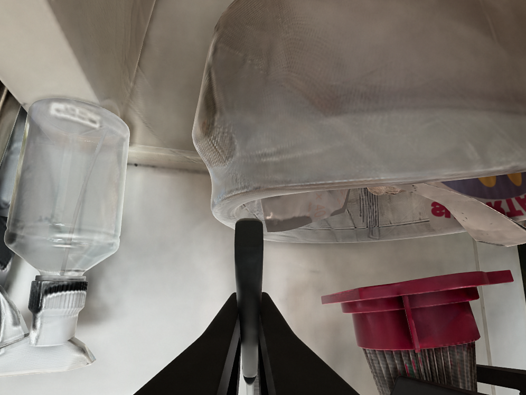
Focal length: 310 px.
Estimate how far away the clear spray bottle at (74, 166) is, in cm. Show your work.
Physical size ≈ 13.4 cm
Edges: (55, 275), (86, 102)
Size in the image = √((86 - 55)² + (275 - 102)²) = 176 px
Depth = focal length · physical size / size in the image = 310 · 13.4 / 176 = 23.6 cm
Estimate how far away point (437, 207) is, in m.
0.323
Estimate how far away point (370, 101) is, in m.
0.140
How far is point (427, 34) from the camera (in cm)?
14.1
